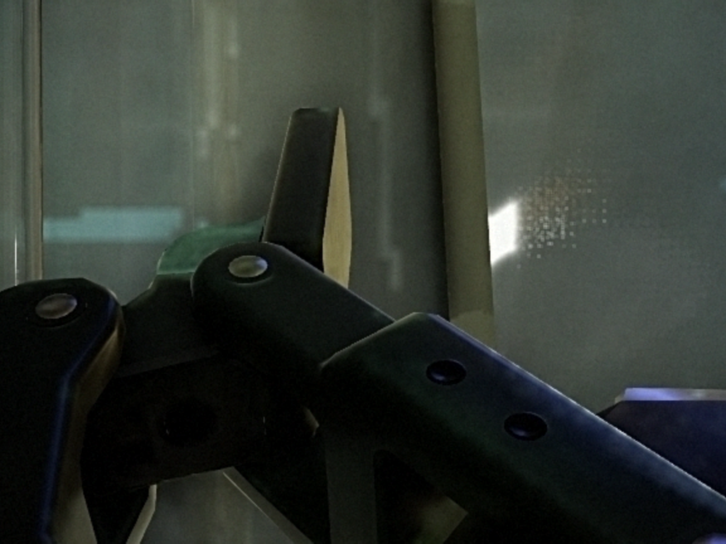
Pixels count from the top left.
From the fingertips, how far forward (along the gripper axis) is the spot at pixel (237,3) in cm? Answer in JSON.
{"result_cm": 0.6}
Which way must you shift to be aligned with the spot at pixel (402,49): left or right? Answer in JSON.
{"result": "left"}
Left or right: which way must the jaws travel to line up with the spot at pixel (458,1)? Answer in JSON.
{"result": "left"}
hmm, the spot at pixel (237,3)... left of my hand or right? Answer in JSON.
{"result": "left"}
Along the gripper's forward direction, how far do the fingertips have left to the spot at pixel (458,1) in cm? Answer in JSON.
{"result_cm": 1.4}
